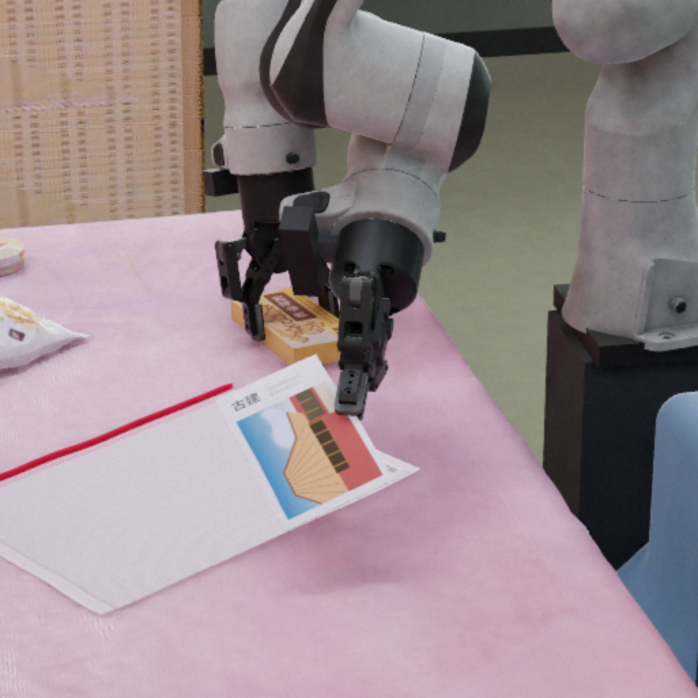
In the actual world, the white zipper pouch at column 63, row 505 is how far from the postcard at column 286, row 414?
roughly 0.22 metres
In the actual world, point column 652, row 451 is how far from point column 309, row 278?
roughly 0.48 metres
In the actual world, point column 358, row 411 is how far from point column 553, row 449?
roughly 0.56 metres
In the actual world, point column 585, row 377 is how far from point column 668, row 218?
roughly 0.18 metres
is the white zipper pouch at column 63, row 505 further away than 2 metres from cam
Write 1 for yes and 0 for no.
0
